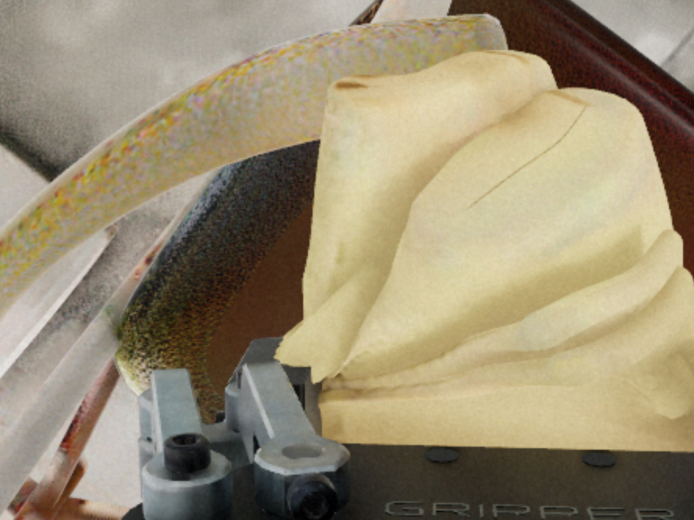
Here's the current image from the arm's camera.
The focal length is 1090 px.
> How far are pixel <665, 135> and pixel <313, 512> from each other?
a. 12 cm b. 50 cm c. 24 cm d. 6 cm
b.
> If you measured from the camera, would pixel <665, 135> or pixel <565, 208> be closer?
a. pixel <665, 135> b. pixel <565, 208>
b.
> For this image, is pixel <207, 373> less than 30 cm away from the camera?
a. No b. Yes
a.
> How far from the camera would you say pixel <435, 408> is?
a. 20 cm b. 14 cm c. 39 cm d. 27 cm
a.
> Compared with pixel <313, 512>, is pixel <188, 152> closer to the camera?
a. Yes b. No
b.
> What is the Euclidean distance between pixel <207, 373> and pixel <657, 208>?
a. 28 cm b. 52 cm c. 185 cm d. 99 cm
b.
